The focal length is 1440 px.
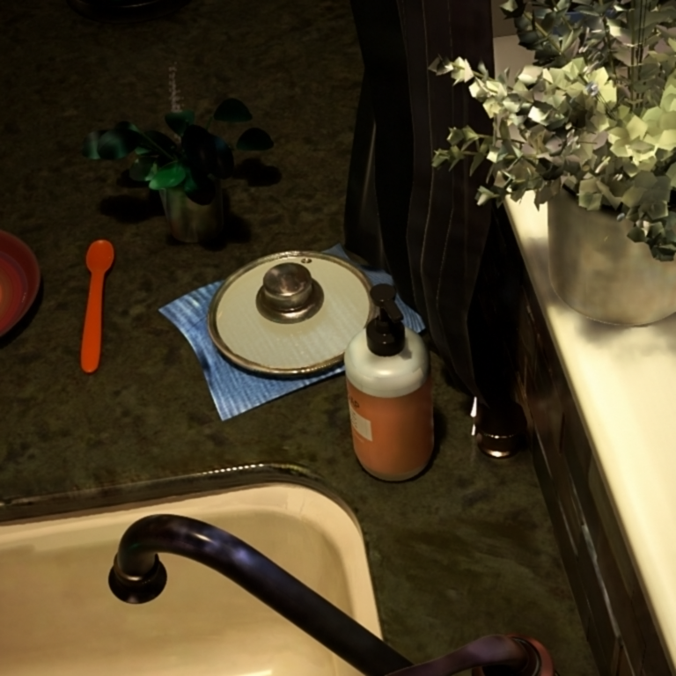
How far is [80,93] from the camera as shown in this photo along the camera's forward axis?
157.4 cm

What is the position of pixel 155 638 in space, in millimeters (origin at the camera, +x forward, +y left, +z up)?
(1275, 162, -266)

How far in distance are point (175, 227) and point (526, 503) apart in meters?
0.450

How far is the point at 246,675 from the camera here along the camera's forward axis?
128.2cm

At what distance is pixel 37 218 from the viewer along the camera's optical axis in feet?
4.675

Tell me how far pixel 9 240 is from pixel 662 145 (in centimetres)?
79.5

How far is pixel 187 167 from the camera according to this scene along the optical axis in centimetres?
130.3

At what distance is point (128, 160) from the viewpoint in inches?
58.42

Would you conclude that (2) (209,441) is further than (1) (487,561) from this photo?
Yes

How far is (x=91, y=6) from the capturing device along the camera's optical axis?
5.446ft

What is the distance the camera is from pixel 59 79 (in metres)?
1.596

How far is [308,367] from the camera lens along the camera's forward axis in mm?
1232

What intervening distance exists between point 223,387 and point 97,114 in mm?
441

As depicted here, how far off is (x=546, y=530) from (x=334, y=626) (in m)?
0.350

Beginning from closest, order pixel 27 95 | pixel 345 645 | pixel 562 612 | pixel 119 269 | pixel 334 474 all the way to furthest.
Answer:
pixel 345 645, pixel 562 612, pixel 334 474, pixel 119 269, pixel 27 95

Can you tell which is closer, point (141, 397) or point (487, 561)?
point (487, 561)

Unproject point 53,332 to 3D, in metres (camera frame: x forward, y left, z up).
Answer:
(1.308, 0.259, 0.005)
